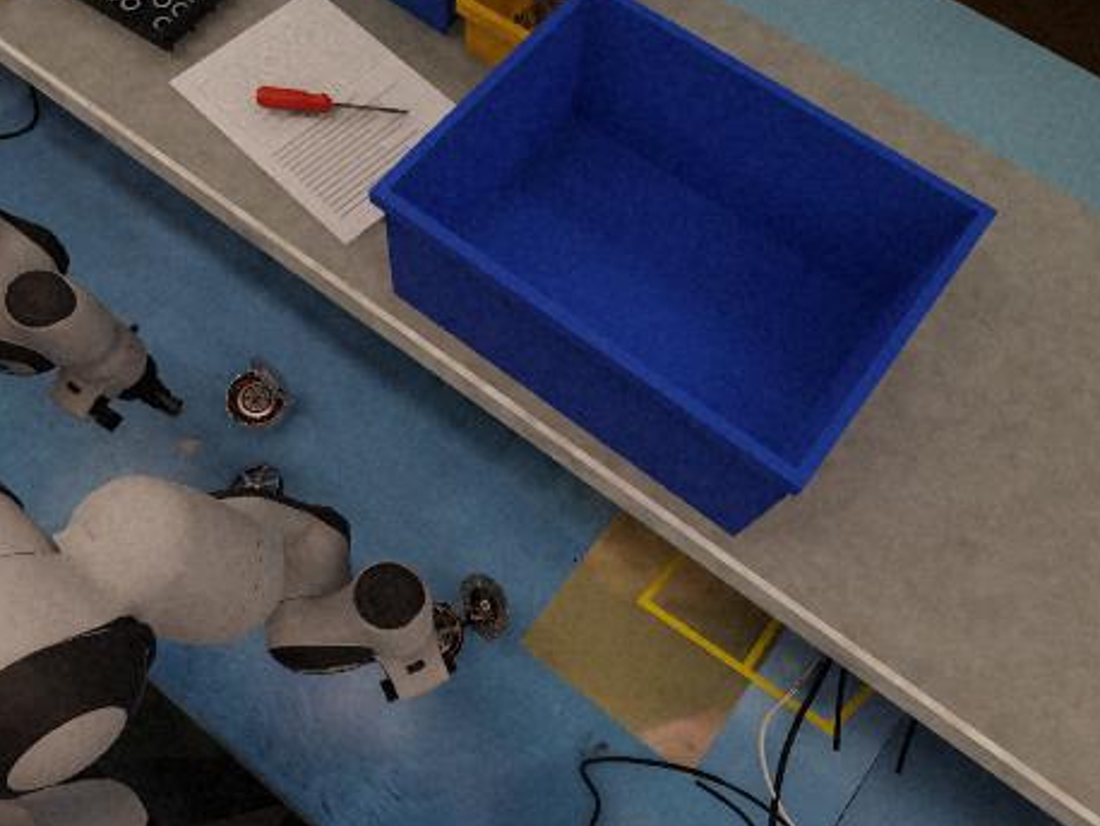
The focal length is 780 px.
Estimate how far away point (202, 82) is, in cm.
86.6
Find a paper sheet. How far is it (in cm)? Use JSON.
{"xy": [284, 42], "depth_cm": 88.6}
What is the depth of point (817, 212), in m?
0.745
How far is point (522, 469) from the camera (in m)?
1.232
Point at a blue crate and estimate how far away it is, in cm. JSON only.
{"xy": [688, 229], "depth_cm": 80.9}
